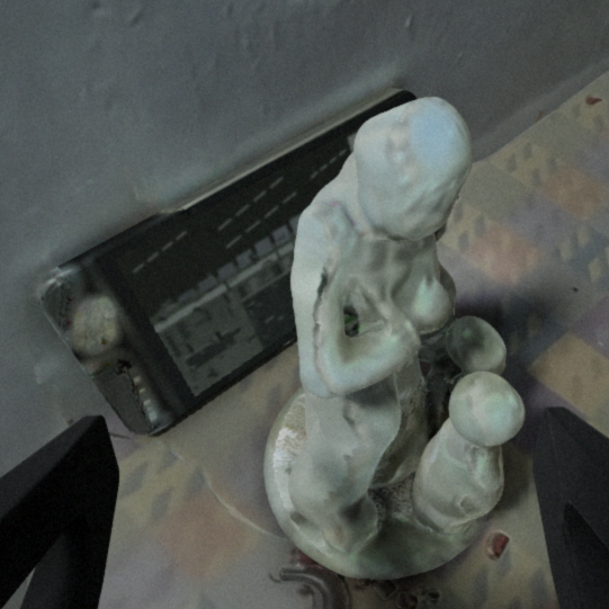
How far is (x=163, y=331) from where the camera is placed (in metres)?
0.236

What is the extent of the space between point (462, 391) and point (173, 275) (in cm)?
10.9

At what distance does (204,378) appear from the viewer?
0.253m

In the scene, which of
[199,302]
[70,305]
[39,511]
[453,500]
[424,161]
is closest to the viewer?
[39,511]

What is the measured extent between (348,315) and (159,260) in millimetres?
95

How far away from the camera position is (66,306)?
21.4 cm

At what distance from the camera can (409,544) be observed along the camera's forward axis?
214mm

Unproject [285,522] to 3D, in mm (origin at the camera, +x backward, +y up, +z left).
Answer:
(-225, -72, 6)

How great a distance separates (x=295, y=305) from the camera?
5.67 inches

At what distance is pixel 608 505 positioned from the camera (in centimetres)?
8.1

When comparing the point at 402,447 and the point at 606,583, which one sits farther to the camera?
the point at 402,447

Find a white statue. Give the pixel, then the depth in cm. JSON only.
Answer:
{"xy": [359, 483], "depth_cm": 19.4}

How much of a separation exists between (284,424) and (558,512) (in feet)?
0.496

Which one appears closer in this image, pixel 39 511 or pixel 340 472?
pixel 39 511

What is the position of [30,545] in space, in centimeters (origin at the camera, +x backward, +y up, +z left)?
(-8.2, -2.8, 3.2)

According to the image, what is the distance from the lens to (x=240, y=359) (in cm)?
25.9

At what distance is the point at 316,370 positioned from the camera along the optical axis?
0.467 ft
